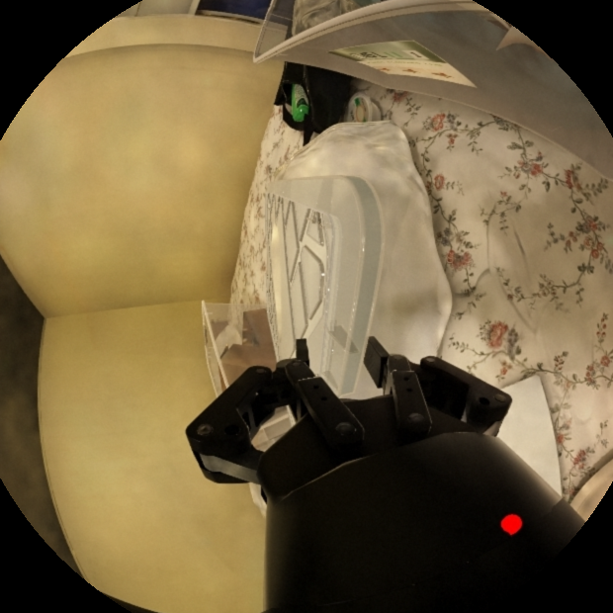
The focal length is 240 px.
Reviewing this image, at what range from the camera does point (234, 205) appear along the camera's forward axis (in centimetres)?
123.0

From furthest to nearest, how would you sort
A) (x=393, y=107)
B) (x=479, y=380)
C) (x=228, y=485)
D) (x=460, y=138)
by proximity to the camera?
(x=228, y=485), (x=393, y=107), (x=460, y=138), (x=479, y=380)

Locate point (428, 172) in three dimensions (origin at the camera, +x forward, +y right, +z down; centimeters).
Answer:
(30.3, 19.0, -20.9)

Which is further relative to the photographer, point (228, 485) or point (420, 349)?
point (228, 485)

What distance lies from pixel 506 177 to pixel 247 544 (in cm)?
196.8

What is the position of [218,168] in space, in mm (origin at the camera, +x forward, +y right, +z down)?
(995, -427, -675)

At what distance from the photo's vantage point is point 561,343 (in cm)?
16.7

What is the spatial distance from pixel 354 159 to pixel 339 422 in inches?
11.68

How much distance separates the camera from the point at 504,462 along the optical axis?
2.7cm

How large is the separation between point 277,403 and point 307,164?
1.056ft

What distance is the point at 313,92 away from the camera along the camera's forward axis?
1.153 ft

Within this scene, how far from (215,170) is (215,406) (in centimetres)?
122.3

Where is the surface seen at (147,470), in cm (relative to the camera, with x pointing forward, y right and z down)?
(103.4, -99.6, 102.0)

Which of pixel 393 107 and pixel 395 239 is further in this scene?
pixel 393 107

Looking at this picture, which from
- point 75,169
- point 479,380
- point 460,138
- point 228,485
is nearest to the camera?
point 479,380

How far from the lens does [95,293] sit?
1260 millimetres

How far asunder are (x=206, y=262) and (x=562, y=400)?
1743 millimetres

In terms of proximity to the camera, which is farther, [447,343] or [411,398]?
[447,343]

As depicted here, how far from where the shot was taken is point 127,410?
1.180 metres

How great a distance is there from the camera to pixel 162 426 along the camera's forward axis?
1.239 m

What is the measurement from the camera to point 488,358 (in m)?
0.259

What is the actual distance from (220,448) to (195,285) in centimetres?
181.3

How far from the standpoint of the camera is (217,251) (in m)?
1.485
